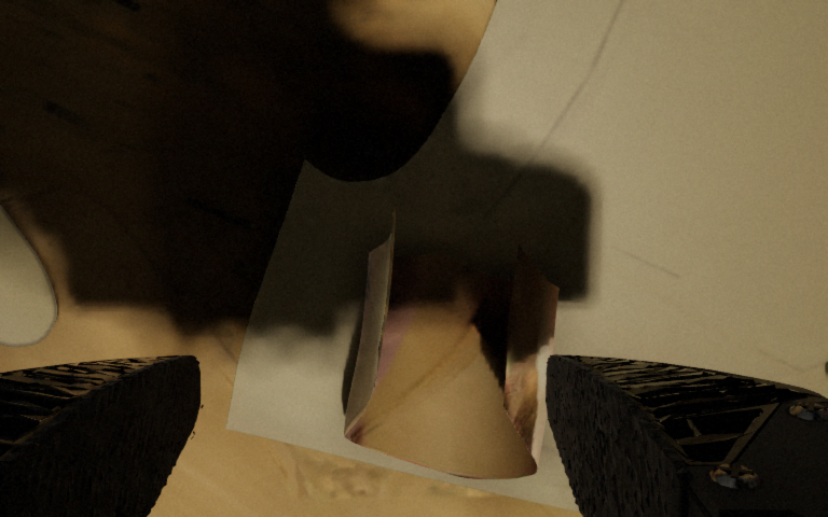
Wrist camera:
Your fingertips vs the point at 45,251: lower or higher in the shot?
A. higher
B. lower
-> B.
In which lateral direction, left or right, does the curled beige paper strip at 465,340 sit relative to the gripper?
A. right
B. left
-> A.
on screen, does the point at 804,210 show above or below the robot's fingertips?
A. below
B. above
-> B.
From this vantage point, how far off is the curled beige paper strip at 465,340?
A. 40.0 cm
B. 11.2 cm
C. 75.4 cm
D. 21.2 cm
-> D.
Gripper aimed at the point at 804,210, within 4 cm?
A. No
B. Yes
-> A.
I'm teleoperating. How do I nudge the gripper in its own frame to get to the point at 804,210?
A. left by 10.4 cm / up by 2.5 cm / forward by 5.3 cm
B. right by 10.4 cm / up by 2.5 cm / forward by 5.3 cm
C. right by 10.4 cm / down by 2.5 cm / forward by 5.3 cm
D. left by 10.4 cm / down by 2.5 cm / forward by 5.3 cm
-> B.
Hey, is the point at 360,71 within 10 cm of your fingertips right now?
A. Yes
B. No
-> A.
